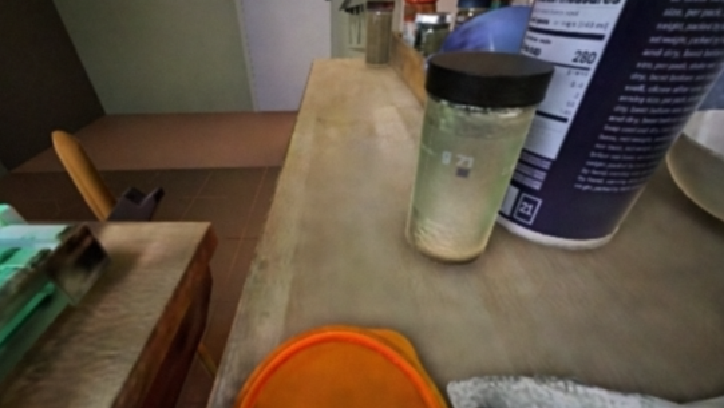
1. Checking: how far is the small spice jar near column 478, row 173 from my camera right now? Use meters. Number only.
0.138
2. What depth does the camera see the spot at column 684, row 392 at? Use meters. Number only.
0.131
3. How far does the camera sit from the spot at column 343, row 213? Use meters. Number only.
0.211
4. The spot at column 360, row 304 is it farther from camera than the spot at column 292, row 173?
Nope
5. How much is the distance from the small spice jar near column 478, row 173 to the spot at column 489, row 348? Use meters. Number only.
0.078
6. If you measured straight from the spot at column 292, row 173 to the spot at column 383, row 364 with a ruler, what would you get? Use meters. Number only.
0.171
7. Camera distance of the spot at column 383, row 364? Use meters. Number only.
0.124
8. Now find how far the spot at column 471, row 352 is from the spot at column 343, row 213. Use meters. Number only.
0.112
